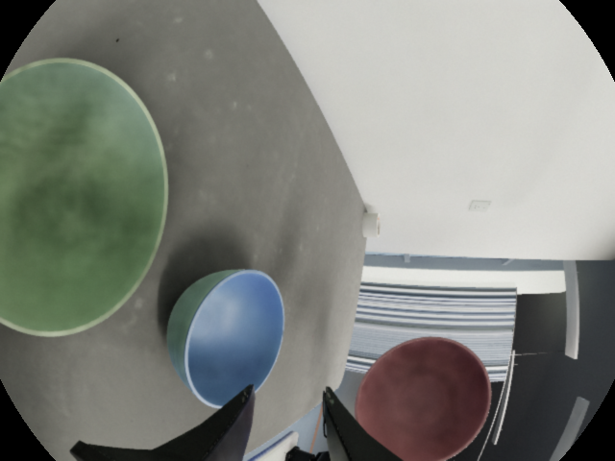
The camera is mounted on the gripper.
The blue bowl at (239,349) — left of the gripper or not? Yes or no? yes
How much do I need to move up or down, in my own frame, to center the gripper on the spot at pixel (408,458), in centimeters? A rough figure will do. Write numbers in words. sixteen centimetres down
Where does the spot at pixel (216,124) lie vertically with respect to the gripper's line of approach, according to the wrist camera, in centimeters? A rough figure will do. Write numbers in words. nineteen centimetres up
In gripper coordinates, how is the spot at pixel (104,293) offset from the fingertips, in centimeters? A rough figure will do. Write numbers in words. twelve centimetres to the left / four centimetres up / one centimetre forward
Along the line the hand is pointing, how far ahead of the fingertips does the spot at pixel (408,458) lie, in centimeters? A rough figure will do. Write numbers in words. four centimetres
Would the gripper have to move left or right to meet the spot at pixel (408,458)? right
